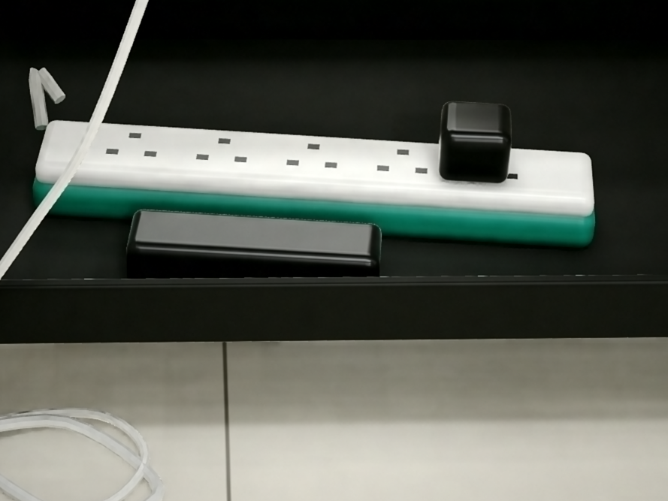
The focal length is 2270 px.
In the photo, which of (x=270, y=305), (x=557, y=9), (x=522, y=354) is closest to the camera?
(x=270, y=305)

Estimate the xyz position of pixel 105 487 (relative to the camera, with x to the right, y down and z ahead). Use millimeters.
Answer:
(-129, 134, 1280)

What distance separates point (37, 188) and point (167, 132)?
0.273ft

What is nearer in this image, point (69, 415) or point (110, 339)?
point (110, 339)

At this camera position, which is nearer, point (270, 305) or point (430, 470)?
point (270, 305)

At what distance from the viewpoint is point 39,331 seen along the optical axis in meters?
1.224

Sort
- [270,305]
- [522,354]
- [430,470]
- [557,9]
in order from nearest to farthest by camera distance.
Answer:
[270,305], [430,470], [522,354], [557,9]

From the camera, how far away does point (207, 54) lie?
146.1cm

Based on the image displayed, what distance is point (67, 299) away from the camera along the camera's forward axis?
1.212 m

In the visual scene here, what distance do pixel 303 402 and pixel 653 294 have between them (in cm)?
23.1

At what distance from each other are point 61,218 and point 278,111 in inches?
6.77

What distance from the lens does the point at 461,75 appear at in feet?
4.767

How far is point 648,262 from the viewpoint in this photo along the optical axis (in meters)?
1.301

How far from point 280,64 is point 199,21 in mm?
61

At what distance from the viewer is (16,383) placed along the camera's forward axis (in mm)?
1349

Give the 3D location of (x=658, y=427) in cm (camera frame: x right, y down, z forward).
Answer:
(19.2, 10.5, 133.9)

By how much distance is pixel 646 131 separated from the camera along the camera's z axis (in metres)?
1.410

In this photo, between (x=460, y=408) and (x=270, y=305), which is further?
(x=460, y=408)

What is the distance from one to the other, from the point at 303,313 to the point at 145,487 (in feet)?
0.474

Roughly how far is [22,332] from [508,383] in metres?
0.310

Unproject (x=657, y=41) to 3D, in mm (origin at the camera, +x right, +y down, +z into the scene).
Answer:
(213, -138, 1496)

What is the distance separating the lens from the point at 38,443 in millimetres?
1307

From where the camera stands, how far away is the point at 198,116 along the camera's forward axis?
1.404 meters
